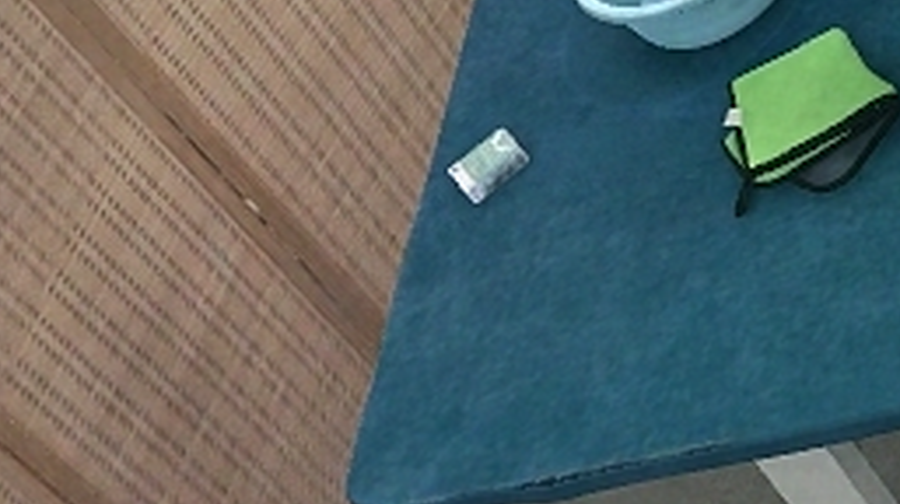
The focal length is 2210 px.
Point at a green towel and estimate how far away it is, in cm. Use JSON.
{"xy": [842, 103], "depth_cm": 209.0}
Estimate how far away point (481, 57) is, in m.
2.488
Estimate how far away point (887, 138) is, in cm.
206.3
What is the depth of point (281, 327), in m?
3.051
